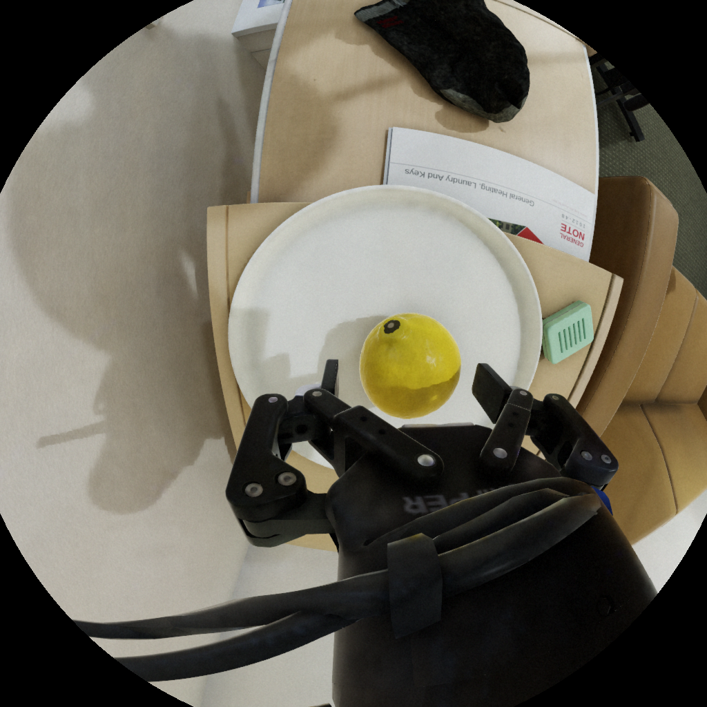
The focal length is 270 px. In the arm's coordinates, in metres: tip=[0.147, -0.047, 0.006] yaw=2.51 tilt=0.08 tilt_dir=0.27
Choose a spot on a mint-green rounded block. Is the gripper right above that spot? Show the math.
Mint-green rounded block: pixel (561, 329)
Spot straight below the gripper: (401, 341)
Offset right in the picture ≈ 0.142 m
Offset up in the picture ≈ 0.025 m
Picture right, in the arm's axes = (cos(yaw), sin(yaw)) = (cos(2.51), sin(2.51)) = (-0.807, 0.590)
Picture up, in the arm's axes = (-sin(yaw), cos(yaw)) = (-0.590, -0.807)
Move = offset right × picture right + offset up × picture up = 0.142 × (-0.807, 0.590) + 0.025 × (-0.590, -0.807) = (-0.129, 0.064) m
Goal = tip + move = (0.147, -0.047) + (-0.129, 0.064) = (0.018, 0.017) m
Length of the move = √((-0.129)² + 0.064²) = 0.144 m
Lined up (within 0.02 m)? 0.144 ≥ 0.02, so no
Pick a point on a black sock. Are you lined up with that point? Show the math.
Black sock: pixel (453, 72)
Spot straight below the gripper: (401, 341)
Offset right in the picture ≈ 0.039 m
Offset up in the picture ≈ 0.240 m
Picture right, in the arm's axes = (cos(yaw), sin(yaw)) = (cos(2.51), sin(2.51)) = (-0.807, 0.590)
Picture up, in the arm's axes = (-sin(yaw), cos(yaw)) = (-0.590, -0.807)
Move = offset right × picture right + offset up × picture up = 0.039 × (-0.807, 0.590) + 0.240 × (-0.590, -0.807) = (-0.173, -0.171) m
Goal = tip + move = (0.147, -0.047) + (-0.173, -0.171) = (-0.026, -0.218) m
Length of the move = √((-0.173)² + (-0.171)²) = 0.243 m
Lined up (within 0.02 m)? 0.243 ≥ 0.02, so no
